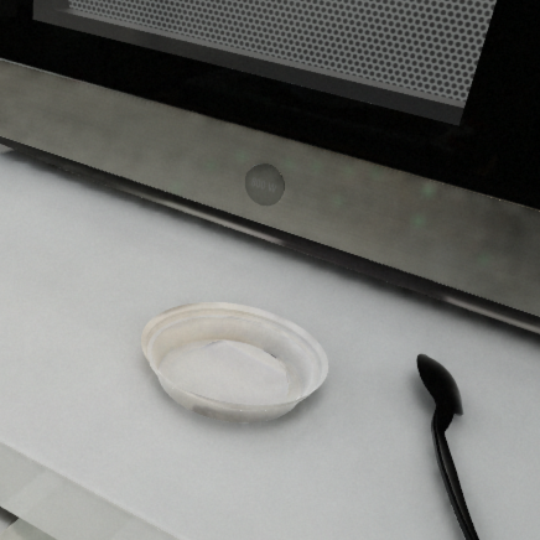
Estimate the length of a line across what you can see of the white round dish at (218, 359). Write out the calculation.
Physical size ≈ 9.2 cm
Edge pixels: (142, 347), (325, 378)
Size in pixels = √((325 − 142)² + (378 − 347)²) = 186 px
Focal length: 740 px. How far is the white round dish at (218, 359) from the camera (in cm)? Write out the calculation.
Depth = focal length × physical size / size in pixels = 740 × 9.2 / 186 = 36.6 cm
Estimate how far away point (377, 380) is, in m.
0.394
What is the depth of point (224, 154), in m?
0.504
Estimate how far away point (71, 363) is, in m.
0.368
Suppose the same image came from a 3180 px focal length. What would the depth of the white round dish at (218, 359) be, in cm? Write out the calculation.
Depth = focal length × physical size / size in pixels = 3180 × 9.2 / 186 = 157.3 cm
